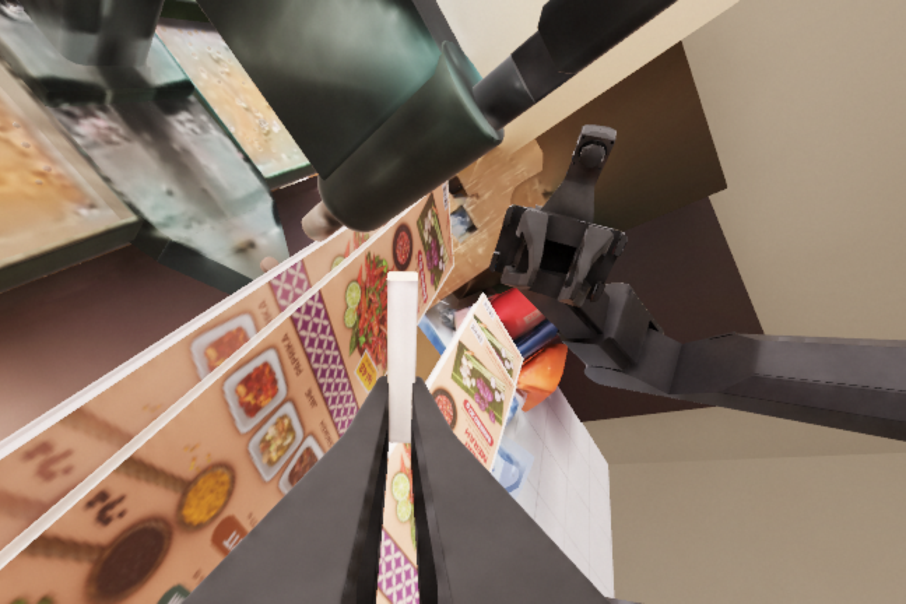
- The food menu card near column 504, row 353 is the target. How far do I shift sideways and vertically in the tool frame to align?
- It's 147 mm right and 243 mm down in the gripper's frame.
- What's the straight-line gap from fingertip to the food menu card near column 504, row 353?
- That's about 421 mm.
